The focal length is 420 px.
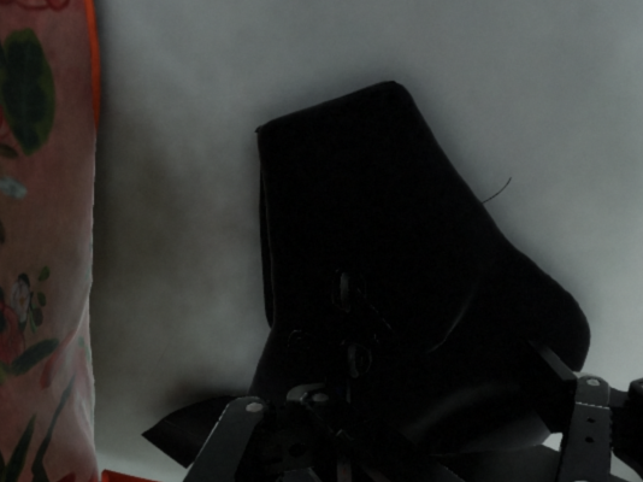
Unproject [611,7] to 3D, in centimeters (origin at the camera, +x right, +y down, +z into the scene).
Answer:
(8.8, -7.6, 9.4)

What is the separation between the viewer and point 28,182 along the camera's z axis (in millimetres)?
102

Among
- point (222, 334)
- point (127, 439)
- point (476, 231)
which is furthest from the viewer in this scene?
point (127, 439)

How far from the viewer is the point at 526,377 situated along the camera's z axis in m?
0.144

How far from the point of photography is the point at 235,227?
161 millimetres

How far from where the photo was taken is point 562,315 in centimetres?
16.1

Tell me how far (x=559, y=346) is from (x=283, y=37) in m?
0.165

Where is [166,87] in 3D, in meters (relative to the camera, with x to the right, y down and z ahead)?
(-0.052, -0.051, 0.125)

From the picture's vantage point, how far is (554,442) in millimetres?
291

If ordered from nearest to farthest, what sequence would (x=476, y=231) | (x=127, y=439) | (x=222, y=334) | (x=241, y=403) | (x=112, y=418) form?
(x=241, y=403)
(x=476, y=231)
(x=222, y=334)
(x=112, y=418)
(x=127, y=439)

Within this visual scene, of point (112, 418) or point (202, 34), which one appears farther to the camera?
point (112, 418)

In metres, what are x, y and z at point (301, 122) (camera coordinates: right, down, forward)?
(-0.006, -0.032, 0.111)

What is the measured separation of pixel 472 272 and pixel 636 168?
82mm

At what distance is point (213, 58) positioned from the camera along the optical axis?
0.391 ft

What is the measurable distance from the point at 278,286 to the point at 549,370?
3.93 inches

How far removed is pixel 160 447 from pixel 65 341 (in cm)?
17.2

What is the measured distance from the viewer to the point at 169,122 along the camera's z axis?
13.4 centimetres

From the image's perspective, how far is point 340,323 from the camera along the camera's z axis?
0.427 feet

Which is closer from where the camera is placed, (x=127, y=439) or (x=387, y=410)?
(x=387, y=410)

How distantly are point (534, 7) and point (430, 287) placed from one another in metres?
0.093

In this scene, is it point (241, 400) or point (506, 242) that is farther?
point (506, 242)

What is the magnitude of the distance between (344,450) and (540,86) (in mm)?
122

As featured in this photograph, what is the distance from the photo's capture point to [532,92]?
4.61 inches
